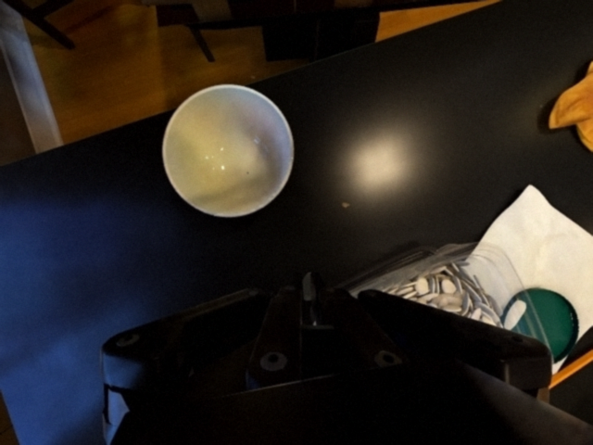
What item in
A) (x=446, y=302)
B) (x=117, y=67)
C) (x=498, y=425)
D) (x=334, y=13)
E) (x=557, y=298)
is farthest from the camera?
(x=117, y=67)

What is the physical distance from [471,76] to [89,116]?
1465mm

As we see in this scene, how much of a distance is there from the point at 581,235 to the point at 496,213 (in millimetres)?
97

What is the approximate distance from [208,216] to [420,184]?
0.255 metres

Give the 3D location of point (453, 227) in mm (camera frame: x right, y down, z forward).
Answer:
(187, 6, 240)

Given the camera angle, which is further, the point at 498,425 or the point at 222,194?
the point at 222,194

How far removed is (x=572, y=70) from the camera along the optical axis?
236 mm

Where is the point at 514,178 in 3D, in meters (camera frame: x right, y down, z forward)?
(0.259, -0.052, 0.239)

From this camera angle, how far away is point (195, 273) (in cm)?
24.3

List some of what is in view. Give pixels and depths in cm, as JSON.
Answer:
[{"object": "pencil", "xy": [566, 373], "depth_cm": 23.2}, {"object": "white bowl", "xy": [242, 152], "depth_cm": 23.2}]

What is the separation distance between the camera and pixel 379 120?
0.239 m

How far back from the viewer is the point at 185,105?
0.175m

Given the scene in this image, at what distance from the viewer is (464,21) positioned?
0.776ft

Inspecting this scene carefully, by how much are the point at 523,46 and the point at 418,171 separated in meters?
0.189

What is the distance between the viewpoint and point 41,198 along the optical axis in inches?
9.55

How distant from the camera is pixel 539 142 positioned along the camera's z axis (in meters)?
0.238

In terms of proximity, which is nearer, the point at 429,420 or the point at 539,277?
the point at 429,420

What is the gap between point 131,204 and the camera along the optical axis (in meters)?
0.242
